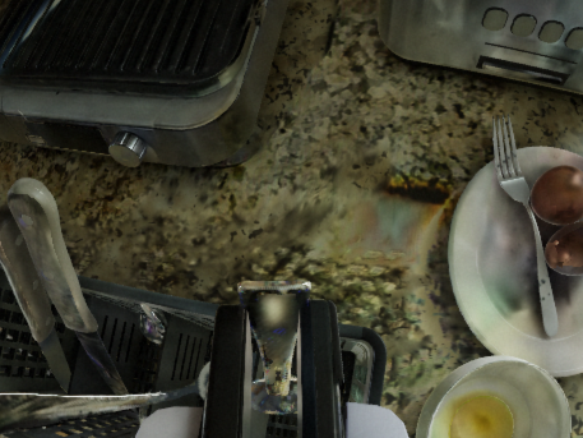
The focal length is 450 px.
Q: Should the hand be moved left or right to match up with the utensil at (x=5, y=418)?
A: Confirmed: left.
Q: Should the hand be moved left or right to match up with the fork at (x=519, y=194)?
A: I'd say right.
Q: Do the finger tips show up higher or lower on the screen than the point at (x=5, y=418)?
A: The finger tips are higher in the image.
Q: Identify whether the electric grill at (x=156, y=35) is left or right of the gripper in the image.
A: Left, no doubt.
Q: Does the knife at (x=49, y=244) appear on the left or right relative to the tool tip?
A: Left for the knife at (x=49, y=244).
